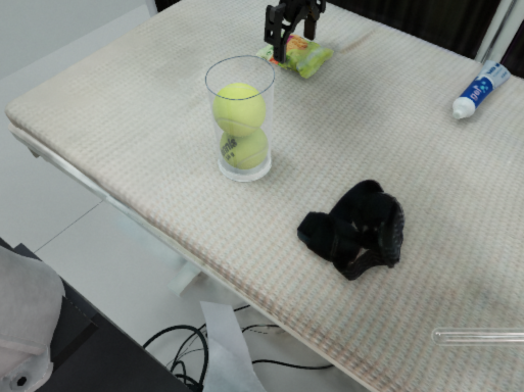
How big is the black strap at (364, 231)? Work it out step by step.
True size: about 12.3 cm
Opposite edges: (321, 257), (403, 209)
Size in pixels = sqrt((403 - 321)^2 + (257 - 209)^2) = 95 px
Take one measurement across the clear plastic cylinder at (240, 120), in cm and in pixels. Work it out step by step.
True size: about 16.6 cm
Opposite edges: (240, 56), (240, 181)
Size in pixels = 181 - 56 = 125 px
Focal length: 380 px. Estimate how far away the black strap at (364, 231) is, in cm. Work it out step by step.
Depth = focal length * true size / size in pixels = 380 * 12.3 / 95 = 49.2 cm
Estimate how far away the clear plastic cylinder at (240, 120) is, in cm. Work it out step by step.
Depth = focal length * true size / size in pixels = 380 * 16.6 / 125 = 50.5 cm
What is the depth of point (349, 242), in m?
0.462
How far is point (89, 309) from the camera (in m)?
0.417
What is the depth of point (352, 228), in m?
0.482
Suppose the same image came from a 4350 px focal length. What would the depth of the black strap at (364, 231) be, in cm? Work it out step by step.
Depth = focal length * true size / size in pixels = 4350 * 12.3 / 95 = 563.2 cm
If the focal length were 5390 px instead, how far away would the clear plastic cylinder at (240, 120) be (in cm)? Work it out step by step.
Depth = focal length * true size / size in pixels = 5390 * 16.6 / 125 = 715.8 cm
